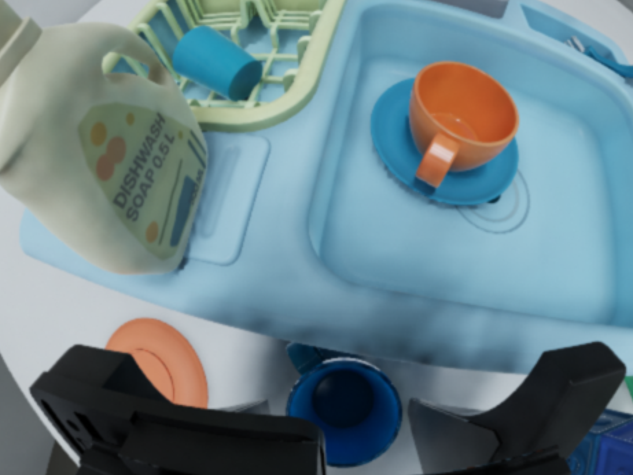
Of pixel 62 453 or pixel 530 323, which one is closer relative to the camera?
pixel 530 323

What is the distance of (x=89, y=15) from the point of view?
354mm

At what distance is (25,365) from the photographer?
0.191m

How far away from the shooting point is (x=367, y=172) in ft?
0.574

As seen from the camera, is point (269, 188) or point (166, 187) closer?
point (166, 187)

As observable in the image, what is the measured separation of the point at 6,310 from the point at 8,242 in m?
0.077

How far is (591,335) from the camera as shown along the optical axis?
8.4 centimetres

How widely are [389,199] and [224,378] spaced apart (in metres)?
0.152

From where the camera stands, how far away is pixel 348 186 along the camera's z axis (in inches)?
6.79

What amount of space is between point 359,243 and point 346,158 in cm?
5.1

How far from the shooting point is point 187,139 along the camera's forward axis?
3.59 inches

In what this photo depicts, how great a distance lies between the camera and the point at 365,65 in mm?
191

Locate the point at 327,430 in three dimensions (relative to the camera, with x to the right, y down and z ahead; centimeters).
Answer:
(0.5, 11.7, 16.3)

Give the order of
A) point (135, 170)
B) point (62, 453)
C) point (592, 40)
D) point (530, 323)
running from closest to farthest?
point (135, 170) < point (530, 323) < point (592, 40) < point (62, 453)

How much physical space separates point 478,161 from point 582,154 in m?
0.128

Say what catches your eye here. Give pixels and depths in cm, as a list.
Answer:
- bottle [80,161]: 5.0 cm
- blue block [613,470]: 8.2 cm
- orange cup [448,107]: 17.3 cm

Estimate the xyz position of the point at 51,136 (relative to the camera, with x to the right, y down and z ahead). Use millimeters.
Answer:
(-49, -20, 41)

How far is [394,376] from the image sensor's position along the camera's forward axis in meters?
0.176
